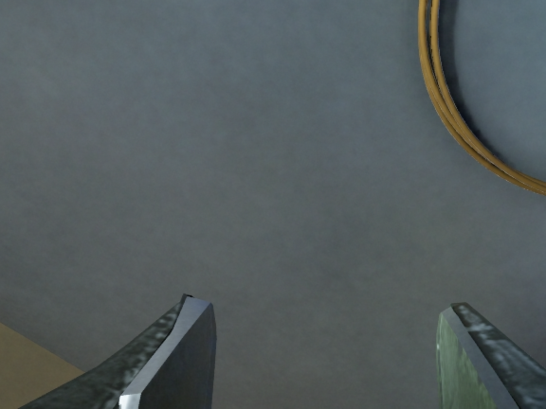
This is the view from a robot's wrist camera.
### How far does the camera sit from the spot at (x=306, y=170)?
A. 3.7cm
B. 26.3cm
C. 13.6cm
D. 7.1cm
B

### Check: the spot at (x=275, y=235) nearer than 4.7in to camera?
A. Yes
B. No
B

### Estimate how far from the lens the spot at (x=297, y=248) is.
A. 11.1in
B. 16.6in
A

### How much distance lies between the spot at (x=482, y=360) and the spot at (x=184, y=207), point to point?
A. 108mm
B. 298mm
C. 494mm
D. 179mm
D

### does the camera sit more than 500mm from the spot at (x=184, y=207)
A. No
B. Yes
A

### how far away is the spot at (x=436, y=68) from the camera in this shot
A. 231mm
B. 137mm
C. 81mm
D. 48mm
A

